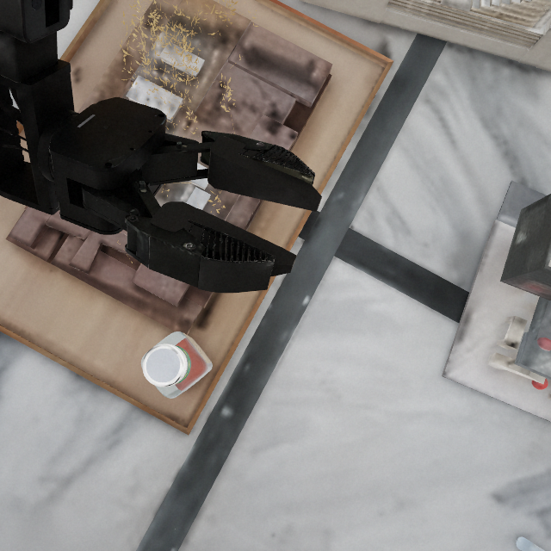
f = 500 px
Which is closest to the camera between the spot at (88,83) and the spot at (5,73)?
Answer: The spot at (5,73).
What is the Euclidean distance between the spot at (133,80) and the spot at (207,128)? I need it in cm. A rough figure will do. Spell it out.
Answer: Twelve centimetres.
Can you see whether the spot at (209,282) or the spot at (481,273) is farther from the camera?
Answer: The spot at (481,273).
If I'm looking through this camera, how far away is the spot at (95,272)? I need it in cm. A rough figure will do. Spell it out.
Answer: Sixty-seven centimetres.
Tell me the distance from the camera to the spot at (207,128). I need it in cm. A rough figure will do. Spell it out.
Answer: Seventy centimetres.
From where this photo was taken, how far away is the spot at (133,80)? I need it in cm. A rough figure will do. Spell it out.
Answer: Seventy centimetres.
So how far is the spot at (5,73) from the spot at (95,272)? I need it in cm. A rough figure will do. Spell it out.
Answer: Forty-one centimetres.
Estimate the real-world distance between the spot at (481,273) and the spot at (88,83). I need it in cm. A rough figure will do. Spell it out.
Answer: Sixty-three centimetres.
